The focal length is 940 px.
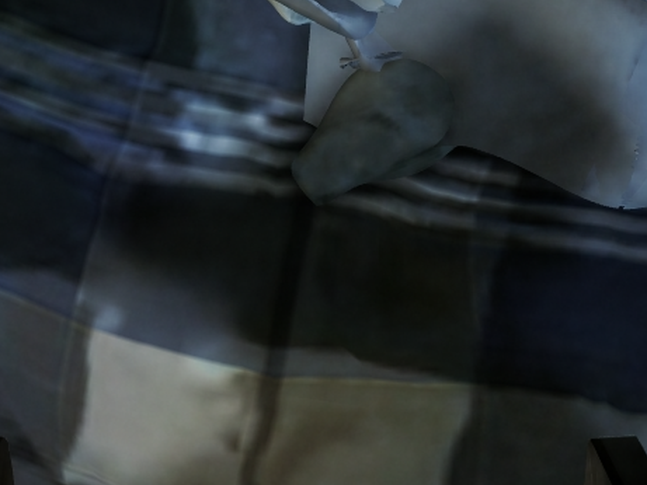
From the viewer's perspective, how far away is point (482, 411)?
36.0cm

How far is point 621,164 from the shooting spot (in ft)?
1.080

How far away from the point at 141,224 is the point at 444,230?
117mm

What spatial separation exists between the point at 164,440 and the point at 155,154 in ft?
0.361

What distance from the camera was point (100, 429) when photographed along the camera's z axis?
1.192 ft

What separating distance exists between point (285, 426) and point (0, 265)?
4.85 inches

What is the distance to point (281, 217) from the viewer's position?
36.2 centimetres

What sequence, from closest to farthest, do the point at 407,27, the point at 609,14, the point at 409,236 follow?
the point at 609,14 → the point at 407,27 → the point at 409,236

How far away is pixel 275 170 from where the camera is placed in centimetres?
36.3

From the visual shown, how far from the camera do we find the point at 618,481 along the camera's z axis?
0.123 meters

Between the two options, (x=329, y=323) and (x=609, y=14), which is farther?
(x=329, y=323)

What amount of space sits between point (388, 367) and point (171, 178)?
0.362 ft

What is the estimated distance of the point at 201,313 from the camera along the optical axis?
0.363 m

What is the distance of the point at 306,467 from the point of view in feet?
1.206

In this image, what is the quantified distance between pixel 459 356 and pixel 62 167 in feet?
0.549

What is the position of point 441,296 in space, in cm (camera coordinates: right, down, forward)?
(4.6, 2.1, 36.4)

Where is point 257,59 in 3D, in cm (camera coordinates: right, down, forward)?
(-2.5, -7.1, 36.5)

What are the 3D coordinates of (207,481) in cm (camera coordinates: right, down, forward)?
(-4.5, 9.3, 36.8)

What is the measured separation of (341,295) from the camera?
0.361 meters

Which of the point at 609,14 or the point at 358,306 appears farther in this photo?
the point at 358,306

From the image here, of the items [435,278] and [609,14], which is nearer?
[609,14]

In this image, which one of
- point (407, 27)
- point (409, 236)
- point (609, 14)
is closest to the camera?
point (609, 14)

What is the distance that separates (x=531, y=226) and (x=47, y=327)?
190 mm
